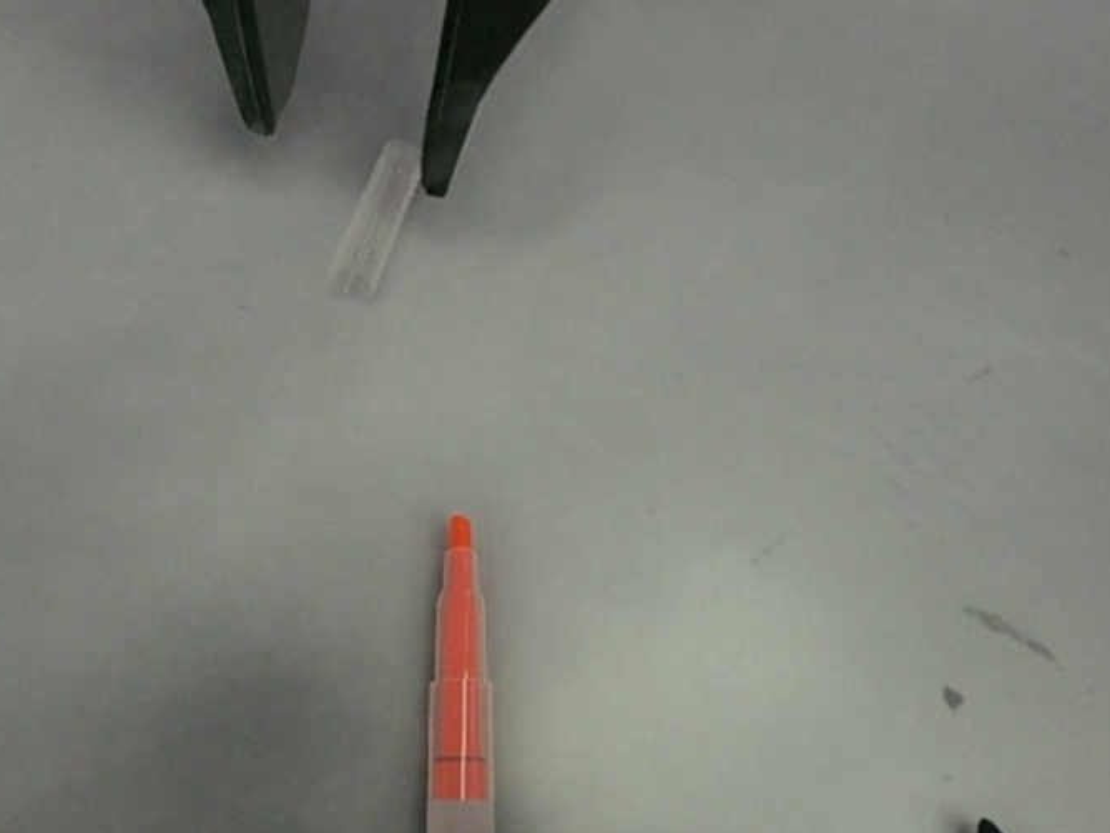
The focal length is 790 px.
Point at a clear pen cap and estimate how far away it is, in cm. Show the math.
Pixel: (378, 236)
Opposite edges: (345, 295), (407, 142)
Size in pixels = sqrt((407 - 345)^2 + (295 - 142)^2) = 165 px
True size ≈ 3.6 cm
Distance from the camera = focal length * true size / size in pixels = 790 * 3.6 / 165 = 17.2 cm
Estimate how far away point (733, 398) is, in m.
0.153
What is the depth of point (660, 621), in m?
0.136
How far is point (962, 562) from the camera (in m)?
0.140
